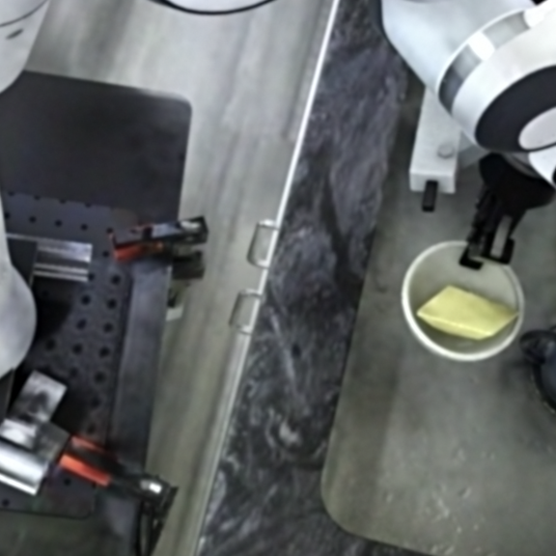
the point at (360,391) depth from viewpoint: 1.186 metres
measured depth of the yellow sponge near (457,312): 1.064 metres
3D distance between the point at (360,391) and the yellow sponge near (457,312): 0.168 metres
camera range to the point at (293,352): 1.039 metres
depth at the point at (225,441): 0.997 metres
